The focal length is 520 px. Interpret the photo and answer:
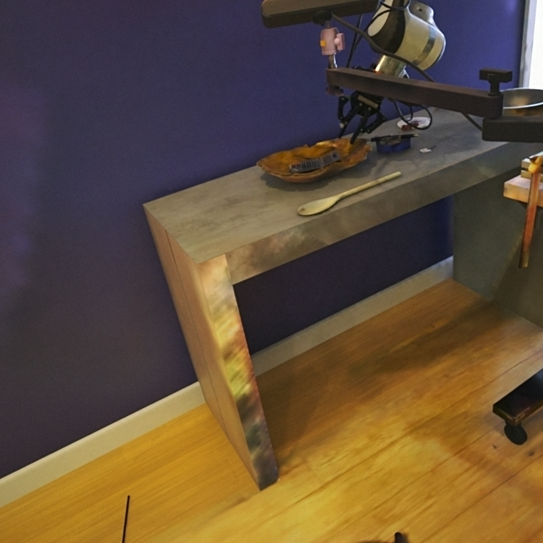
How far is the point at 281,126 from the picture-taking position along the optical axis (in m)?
1.556

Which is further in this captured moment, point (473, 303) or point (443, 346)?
point (473, 303)

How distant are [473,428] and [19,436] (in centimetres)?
133.8

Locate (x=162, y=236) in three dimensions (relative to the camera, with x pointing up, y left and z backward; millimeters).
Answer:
(90, 280, -1337)

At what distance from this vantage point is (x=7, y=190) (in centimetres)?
125.7

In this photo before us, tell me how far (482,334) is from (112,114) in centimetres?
143.8

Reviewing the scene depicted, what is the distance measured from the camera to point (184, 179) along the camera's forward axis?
4.820 feet

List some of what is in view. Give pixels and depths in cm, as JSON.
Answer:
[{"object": "wooden live edge bowl", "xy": [301, 154], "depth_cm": 147.4}, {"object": "wooden spoon", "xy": [328, 202], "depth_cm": 122.6}]

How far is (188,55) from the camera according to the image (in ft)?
4.408

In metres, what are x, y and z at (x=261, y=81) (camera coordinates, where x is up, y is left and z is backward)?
(0.538, 0.029, -1.469)

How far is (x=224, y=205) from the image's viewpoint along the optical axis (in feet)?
4.359

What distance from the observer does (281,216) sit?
121.4 centimetres

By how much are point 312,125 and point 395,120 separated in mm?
303

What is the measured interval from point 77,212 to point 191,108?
0.410 meters

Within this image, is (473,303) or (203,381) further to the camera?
(473,303)

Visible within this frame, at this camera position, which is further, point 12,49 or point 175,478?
point 175,478

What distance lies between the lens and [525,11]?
1.857 metres

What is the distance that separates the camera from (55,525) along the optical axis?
148.3 cm
